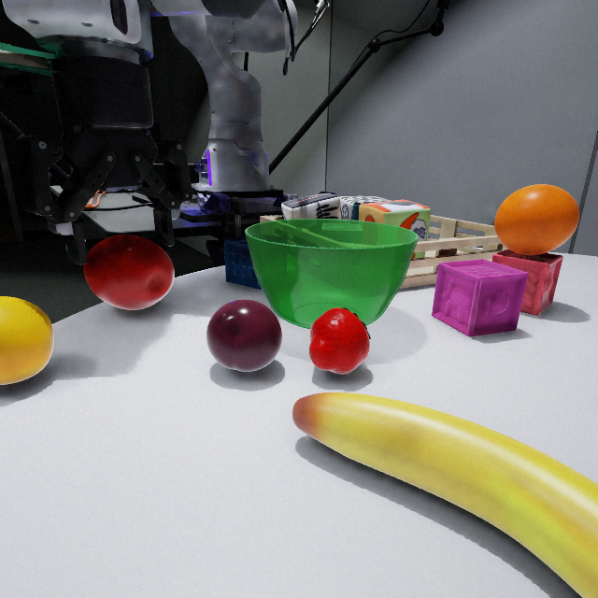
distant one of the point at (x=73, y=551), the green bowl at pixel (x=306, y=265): The green bowl at pixel (x=306, y=265).
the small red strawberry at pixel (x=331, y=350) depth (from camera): 0.264 meters.
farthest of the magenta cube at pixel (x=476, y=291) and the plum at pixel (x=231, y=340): The magenta cube.
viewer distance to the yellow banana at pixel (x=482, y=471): 0.158 meters.
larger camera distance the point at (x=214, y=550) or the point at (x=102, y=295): The point at (x=102, y=295).
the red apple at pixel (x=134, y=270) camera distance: 0.353 meters.
